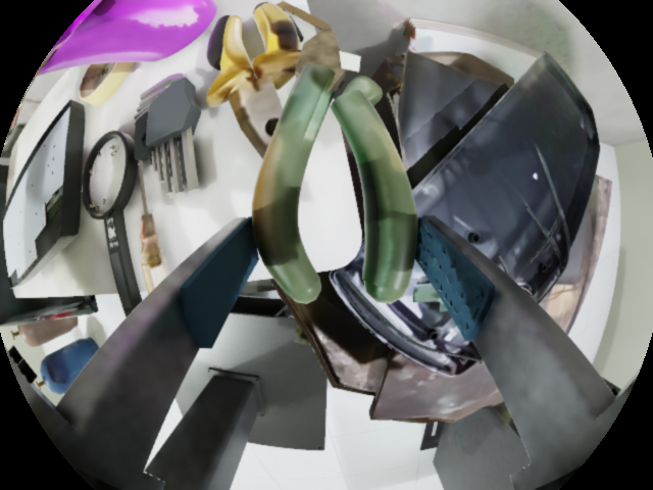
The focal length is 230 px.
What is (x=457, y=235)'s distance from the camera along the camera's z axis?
2.78 inches

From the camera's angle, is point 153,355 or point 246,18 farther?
point 246,18

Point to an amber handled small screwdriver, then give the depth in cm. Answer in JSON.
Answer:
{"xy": [159, 267], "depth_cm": 14.0}

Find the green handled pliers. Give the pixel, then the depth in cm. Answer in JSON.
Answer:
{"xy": [285, 145], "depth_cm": 8.3}

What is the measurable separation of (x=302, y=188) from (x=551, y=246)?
0.30 m

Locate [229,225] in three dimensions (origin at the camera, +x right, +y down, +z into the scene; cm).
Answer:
(-3.7, -0.8, 8.4)

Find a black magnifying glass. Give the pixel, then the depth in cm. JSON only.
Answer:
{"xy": [106, 181], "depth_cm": 14.3}

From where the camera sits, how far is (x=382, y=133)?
0.273 feet

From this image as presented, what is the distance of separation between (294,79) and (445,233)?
0.506 feet

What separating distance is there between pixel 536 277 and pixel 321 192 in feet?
0.88

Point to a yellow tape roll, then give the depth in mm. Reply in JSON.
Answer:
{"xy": [112, 91], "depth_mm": 137}

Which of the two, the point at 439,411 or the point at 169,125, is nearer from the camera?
the point at 169,125

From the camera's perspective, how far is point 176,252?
0.16 m

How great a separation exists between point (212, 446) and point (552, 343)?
1.882 ft

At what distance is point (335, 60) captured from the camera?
3.23 inches

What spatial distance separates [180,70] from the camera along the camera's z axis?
0.14 metres

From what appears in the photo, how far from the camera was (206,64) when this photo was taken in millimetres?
141

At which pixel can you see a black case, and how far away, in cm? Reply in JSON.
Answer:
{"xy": [67, 210], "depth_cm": 13.3}

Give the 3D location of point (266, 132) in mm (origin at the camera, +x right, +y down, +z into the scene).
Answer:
(-33, -63, 116)

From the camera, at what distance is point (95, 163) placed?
0.14 metres

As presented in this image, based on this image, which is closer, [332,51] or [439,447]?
[332,51]

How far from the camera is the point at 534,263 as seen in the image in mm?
196
